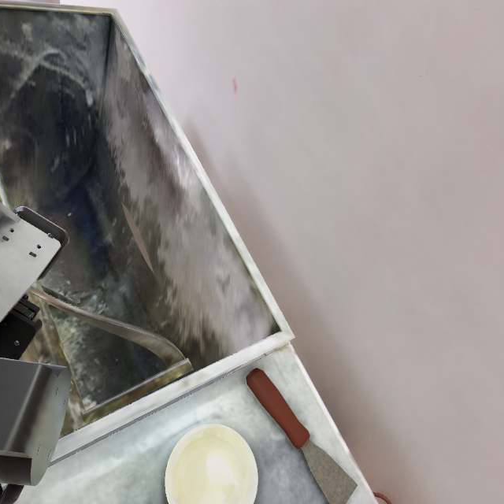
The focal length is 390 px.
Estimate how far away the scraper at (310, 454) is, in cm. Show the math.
Actual size ≈ 15.2 cm
Edge pixels: (246, 376), (348, 499)
Apparent size = √((348 - 246)² + (499 - 376)²) = 160 px
Distance from the camera = focal length × actual size / apparent size = 390 × 15.2 / 160 = 37.0 cm
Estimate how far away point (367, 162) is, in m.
0.379
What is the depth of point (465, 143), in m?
0.305
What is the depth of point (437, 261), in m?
0.346
